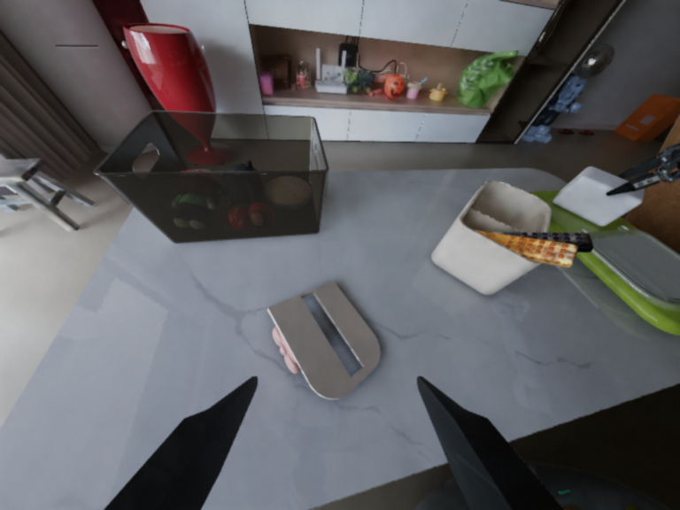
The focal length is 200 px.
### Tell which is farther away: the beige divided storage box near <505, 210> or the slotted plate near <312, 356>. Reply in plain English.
The beige divided storage box, by depth.

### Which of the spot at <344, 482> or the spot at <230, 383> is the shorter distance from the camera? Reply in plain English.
The spot at <344, 482> is nearer.

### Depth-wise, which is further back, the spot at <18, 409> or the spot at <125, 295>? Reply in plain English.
It would be the spot at <125, 295>.

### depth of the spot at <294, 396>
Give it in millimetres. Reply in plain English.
I'd estimate 244 mm.

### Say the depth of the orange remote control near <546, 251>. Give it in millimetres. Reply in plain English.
Somewhere near 269 mm.

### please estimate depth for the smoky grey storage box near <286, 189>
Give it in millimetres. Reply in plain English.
Close to 299 mm.

